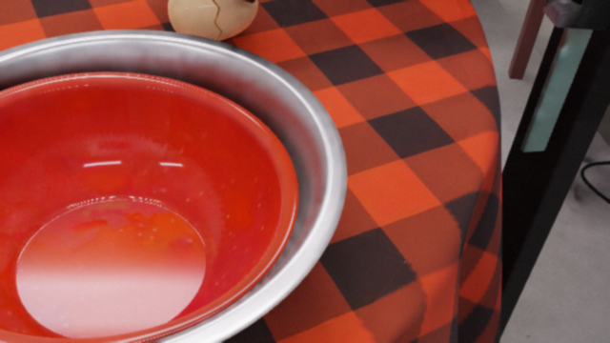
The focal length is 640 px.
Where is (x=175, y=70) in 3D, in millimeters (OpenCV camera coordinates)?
(-67, -53, 335)

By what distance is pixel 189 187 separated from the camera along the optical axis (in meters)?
0.338

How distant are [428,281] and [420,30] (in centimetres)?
23.9

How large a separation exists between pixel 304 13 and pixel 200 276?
268mm

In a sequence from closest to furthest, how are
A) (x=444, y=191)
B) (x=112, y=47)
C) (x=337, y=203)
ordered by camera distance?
(x=337, y=203), (x=112, y=47), (x=444, y=191)

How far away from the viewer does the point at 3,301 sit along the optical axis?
0.278 m

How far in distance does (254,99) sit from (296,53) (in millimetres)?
151

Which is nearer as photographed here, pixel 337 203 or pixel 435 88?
pixel 337 203

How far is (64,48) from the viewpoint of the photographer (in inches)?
12.70

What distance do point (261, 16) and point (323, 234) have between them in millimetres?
298

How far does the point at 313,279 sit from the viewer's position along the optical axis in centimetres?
31.8

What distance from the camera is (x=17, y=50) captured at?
31.5 cm

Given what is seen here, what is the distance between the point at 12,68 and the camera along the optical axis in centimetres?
31.3

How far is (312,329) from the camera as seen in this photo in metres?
0.297

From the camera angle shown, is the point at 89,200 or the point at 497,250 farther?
the point at 497,250

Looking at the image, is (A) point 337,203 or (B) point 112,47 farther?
(B) point 112,47

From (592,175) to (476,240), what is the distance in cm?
117.6

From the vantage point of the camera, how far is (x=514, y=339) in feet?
3.775

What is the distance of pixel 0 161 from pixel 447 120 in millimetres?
261

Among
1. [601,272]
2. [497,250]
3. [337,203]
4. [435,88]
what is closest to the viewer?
[337,203]

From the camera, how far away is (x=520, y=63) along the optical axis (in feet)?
5.591

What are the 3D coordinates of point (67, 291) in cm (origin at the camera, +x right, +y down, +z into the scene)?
(-10.7, 5.4, 29.0)

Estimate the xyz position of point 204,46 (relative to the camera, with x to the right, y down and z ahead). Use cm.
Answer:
(-5.1, -6.4, 32.7)
